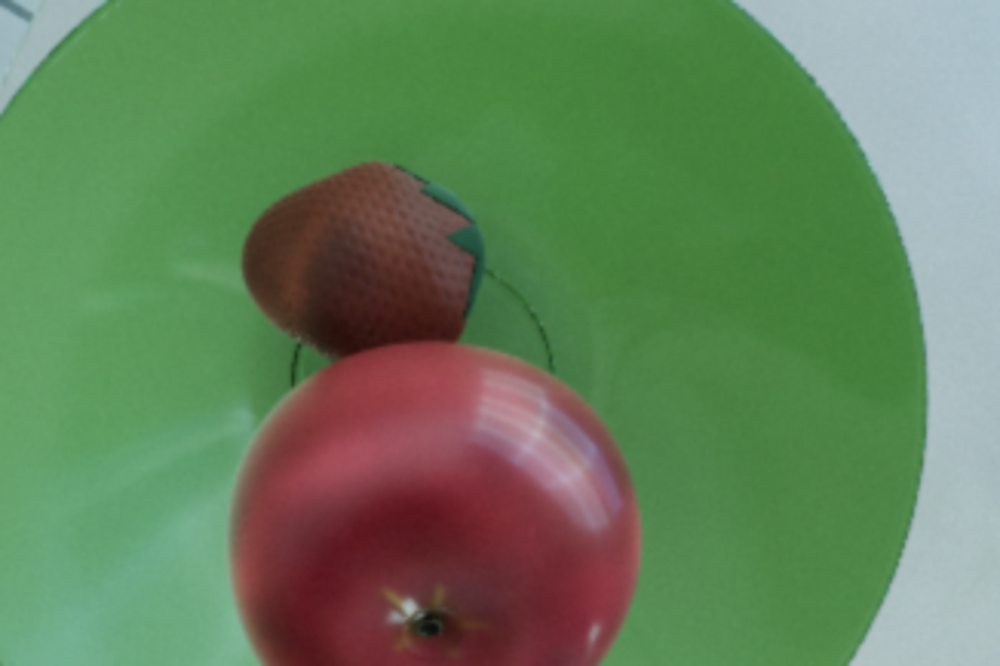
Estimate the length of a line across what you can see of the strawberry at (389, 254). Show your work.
Real size ≈ 4.8 cm
Endpoints: (242, 278), (484, 240)
Size in the image = √((484 − 242)² + (278 − 240)²) = 245 px
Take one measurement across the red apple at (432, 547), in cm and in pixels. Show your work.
Real size ≈ 6.4 cm
Endpoints: (223, 547), (640, 547)
Size in the image = 640 − 223 = 417 px
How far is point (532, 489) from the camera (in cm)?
8.9
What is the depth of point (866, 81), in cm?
15.9
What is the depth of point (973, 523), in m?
0.189
